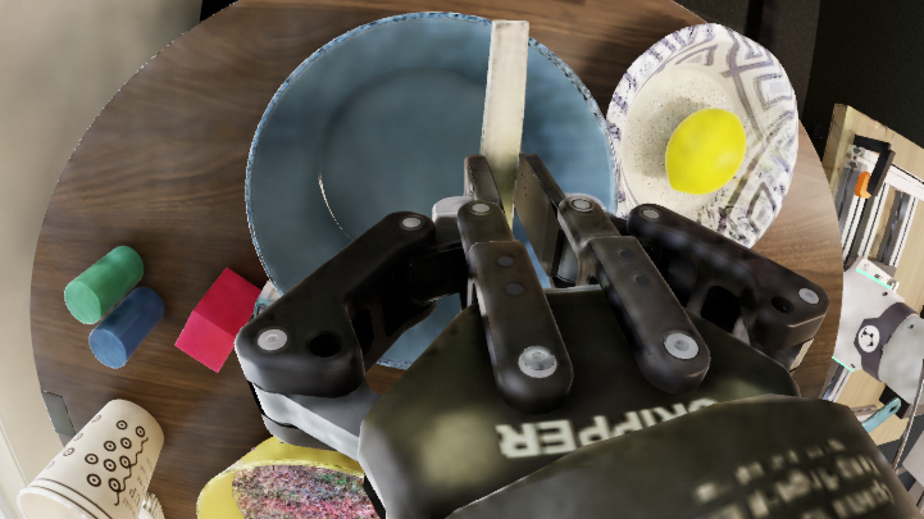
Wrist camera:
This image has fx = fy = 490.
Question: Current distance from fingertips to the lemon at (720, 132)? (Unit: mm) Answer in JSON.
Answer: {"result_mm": 158}

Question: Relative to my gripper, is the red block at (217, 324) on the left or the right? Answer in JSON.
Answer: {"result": "left"}

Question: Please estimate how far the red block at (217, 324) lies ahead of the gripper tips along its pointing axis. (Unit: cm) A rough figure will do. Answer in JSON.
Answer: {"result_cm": 3}

